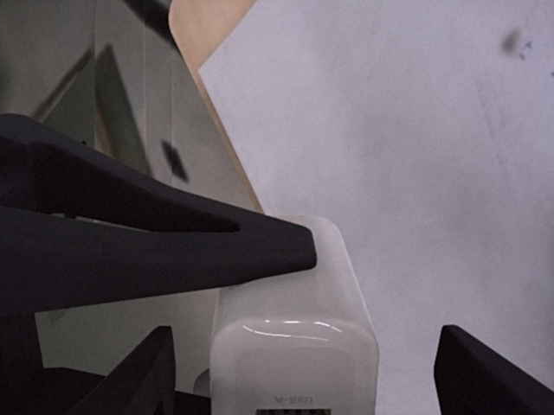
(1) How far back is the spot at (x=145, y=104) relative to the spot at (x=280, y=387), as seen by the camera?
Solution: 124.1 cm.
(2) The spot at (x=48, y=284) from the spot at (x=145, y=104), distance?
Solution: 130.2 cm.
(3) What distance separates the spot at (x=314, y=219) from the camera?
Solution: 13.0 cm.
(4) Relative to the camera, is the spot at (x=133, y=276) nearer than the spot at (x=441, y=313)? Reply YES or NO.
Solution: YES.
(5) quick check: the spot at (x=48, y=284) or the spot at (x=538, y=283) closer to cam?
Solution: The spot at (x=48, y=284).
(6) How far from the spot at (x=133, y=276) is the spot at (x=441, y=313)?
Solution: 17.9 cm.
(7) Quick check: how far is the spot at (x=280, y=387) from the spot at (x=538, y=283)?
Solution: 16.2 cm.
